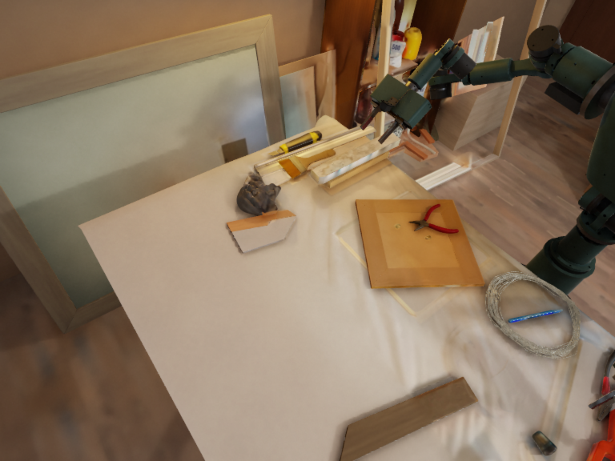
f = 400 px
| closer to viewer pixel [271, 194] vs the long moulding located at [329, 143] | pixel [271, 194] |
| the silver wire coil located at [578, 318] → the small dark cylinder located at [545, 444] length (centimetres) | 30.8 |
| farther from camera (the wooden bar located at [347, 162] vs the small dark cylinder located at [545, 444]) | wooden bar |
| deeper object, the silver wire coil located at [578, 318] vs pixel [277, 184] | pixel [277, 184] |
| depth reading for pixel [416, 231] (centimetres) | 101.4 |
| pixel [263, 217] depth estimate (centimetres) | 101.5 |
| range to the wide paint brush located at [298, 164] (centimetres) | 113.7 |
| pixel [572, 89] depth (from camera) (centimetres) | 103.3 |
